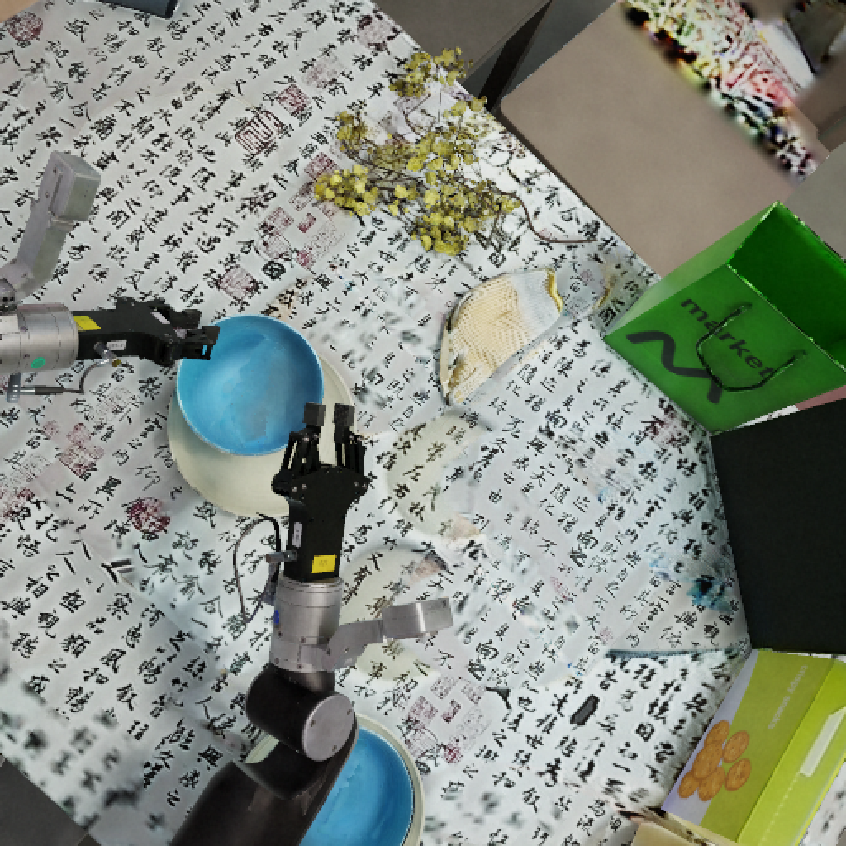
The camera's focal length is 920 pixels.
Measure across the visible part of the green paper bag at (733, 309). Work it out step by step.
Physical size ≈ 21.0 cm
Edges: (683, 262), (824, 393)
Apparent size = √((824 − 683)² + (393 − 262)²) = 192 px
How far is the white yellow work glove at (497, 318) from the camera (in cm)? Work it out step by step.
Physical size ≈ 18.0 cm
Edges: (439, 368), (554, 270)
Apparent size = √((554 − 439)² + (368 − 270)²) = 151 px
Distance = focal length × physical size / apparent size = 920 × 18.0 / 151 = 109.7 cm
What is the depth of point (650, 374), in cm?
111.0
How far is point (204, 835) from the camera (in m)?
0.74
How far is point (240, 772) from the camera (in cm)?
76.5
